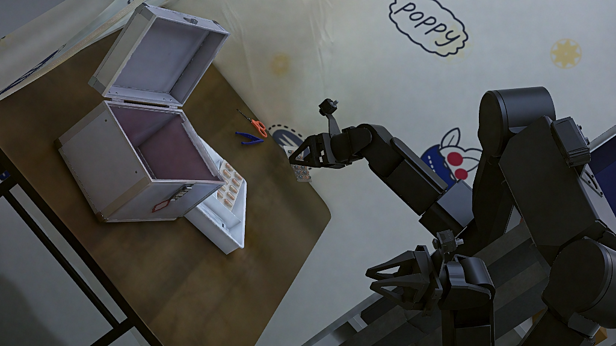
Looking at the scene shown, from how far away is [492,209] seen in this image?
8.482ft

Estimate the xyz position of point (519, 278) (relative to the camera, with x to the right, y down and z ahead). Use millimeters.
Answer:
(372, 186, 2402)

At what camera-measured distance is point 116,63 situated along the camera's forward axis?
216.9 centimetres

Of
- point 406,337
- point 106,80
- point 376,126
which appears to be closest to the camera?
point 106,80

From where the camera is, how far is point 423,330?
255.4 cm

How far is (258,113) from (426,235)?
46.3 cm

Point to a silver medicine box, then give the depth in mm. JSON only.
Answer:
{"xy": [166, 59], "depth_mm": 2329}

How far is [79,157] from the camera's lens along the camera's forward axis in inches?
86.39

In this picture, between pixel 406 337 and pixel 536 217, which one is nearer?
pixel 536 217

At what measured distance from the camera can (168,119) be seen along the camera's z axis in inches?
94.67

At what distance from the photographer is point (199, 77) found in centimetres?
239.0

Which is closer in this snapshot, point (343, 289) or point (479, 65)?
point (479, 65)

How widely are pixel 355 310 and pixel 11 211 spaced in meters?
0.922

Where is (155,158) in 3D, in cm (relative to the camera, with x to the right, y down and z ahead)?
(-27.1, -2.6, 242.4)

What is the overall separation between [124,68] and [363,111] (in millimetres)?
853

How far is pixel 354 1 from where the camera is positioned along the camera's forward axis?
289.4 cm

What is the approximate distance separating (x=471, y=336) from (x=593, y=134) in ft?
2.752

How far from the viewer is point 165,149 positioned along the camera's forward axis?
2.417 metres
